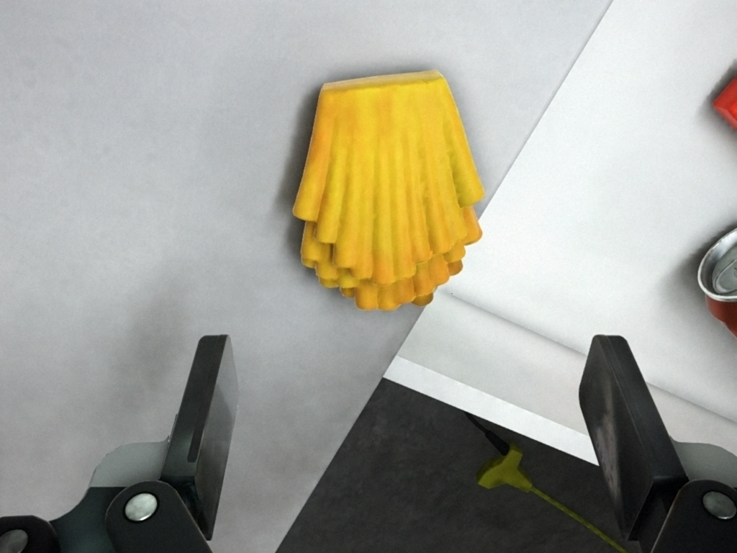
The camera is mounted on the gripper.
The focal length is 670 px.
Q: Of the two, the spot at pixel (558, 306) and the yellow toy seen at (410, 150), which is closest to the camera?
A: yellow toy seen at (410, 150)
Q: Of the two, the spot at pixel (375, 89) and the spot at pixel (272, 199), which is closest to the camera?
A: spot at pixel (375, 89)
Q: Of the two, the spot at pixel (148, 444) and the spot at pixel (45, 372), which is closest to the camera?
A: spot at pixel (148, 444)
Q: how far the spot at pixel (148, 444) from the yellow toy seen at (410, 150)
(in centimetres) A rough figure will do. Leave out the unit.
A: 9
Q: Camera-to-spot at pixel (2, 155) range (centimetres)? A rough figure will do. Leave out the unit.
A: 19
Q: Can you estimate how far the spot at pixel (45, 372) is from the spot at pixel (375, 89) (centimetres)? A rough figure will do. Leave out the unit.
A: 15
